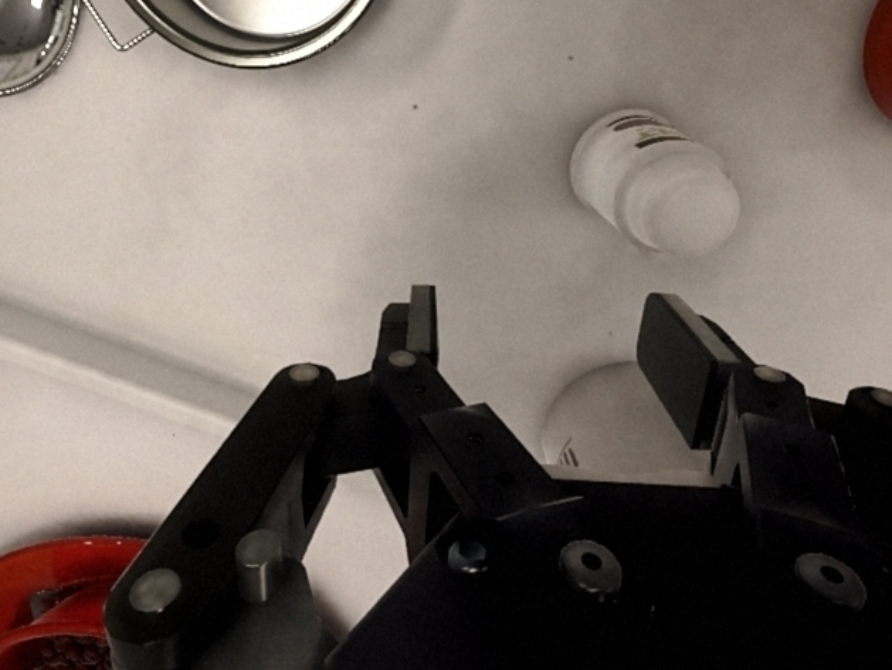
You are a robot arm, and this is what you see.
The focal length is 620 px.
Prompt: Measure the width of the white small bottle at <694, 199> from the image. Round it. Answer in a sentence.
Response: To fit around the white small bottle at <694, 199>, the fingers should spread 4 cm.

